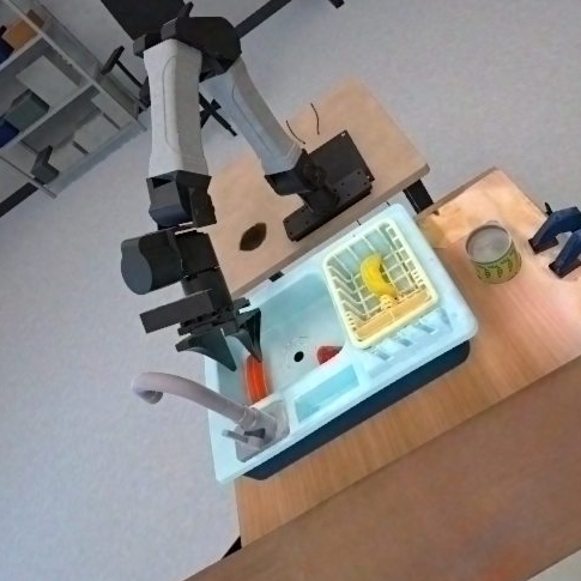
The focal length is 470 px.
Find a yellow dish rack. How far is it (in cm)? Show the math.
Position in the image: (379, 330)
Opposite edges: (337, 306), (418, 258)
Size in the image = sqrt((418 - 337)**2 + (306 - 258)**2) = 94 px
True size ~ 13.0 cm
Distance = focal length * true size / size in the image = 470 * 13.0 / 94 = 65.0 cm
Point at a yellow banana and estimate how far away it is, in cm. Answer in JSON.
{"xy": [374, 273], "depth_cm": 70.2}
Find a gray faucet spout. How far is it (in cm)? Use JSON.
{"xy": [201, 395], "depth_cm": 50.5}
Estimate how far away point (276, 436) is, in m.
0.586
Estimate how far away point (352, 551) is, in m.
0.463
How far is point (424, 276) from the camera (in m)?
0.618
